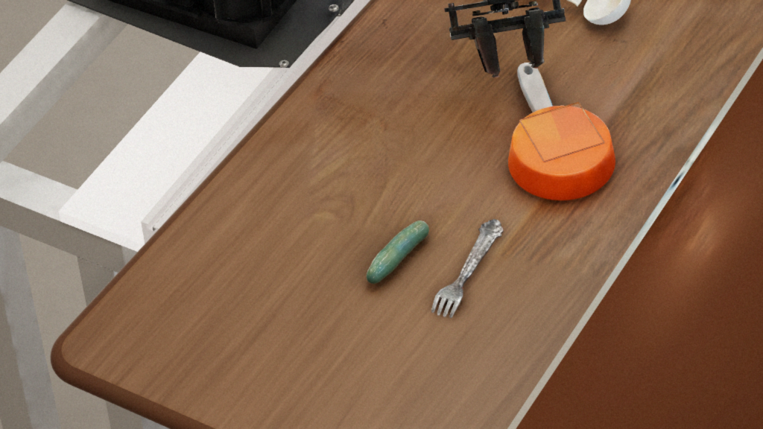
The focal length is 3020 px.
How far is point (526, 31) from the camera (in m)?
2.58
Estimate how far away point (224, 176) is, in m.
2.60
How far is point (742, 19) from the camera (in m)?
2.69
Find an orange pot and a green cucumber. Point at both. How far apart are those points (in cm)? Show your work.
Orange pot: at (553, 161), depth ≈ 254.3 cm
Green cucumber: at (375, 270), depth ≈ 248.6 cm
Gap in the image plane ≈ 17.5 cm
Depth gap = 254.3 - 248.6 = 5.7 cm
Straight-line distance = √(gap in the image plane² + depth gap²) = √(17.5² + 5.7²) = 18.4 cm
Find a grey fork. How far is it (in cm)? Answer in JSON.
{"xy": [492, 226], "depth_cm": 252.8}
